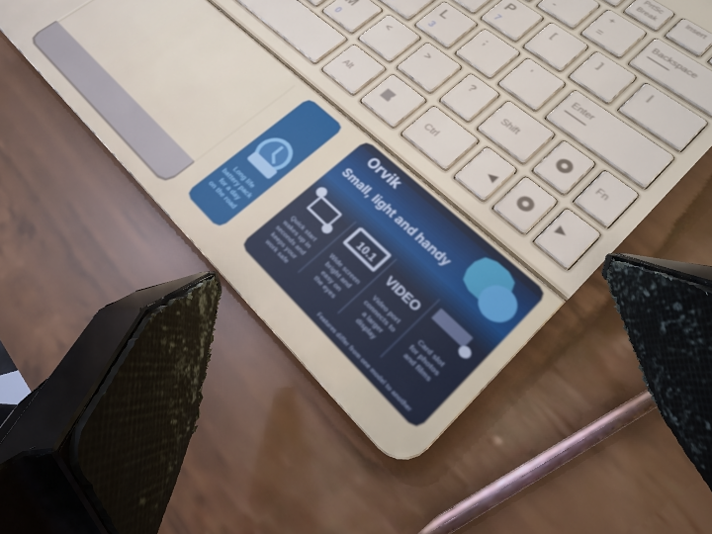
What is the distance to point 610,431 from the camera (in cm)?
11.8

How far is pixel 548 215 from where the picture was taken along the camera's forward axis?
0.13 meters

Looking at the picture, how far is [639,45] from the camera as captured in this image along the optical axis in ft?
0.48

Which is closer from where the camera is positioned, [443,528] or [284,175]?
[443,528]

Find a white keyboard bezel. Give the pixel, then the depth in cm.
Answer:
[694,1], 15.2 cm

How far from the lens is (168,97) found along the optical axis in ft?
0.49

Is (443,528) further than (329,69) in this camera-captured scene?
No

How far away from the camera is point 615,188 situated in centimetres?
12.9

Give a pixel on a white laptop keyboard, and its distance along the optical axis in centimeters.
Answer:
(616,136), 13.5 centimeters

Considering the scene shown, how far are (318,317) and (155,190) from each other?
6.2 cm

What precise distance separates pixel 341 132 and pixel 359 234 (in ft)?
0.11

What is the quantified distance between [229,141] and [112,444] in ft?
0.33

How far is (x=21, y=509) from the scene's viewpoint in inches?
2.11

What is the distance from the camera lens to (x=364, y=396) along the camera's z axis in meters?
0.11

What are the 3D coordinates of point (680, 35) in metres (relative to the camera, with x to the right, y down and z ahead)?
(0.100, -0.072, 0.147)

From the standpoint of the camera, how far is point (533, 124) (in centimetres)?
13.8

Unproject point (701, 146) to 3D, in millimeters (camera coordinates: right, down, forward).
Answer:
(97, -34, 133)

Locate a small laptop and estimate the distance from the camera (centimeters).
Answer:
(319,236), 13.0 centimeters

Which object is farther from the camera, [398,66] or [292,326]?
[398,66]

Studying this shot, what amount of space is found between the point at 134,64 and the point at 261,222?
0.07m
